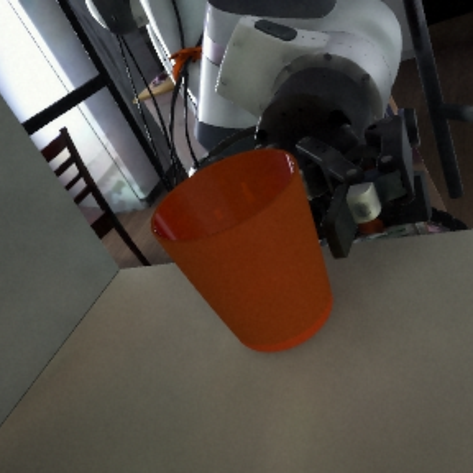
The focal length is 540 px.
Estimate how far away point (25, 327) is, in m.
0.34
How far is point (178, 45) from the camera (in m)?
0.61
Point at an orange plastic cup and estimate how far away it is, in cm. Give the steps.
Pixel: (227, 222)
Edges: (203, 169), (321, 326)
Apparent size = √((321 − 203)² + (326 − 169)²) = 196 px
Real size ≈ 10.3 cm
Distance = focal length × real size ÷ apparent size = 540 × 10.3 ÷ 196 = 28.4 cm
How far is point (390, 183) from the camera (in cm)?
28.1
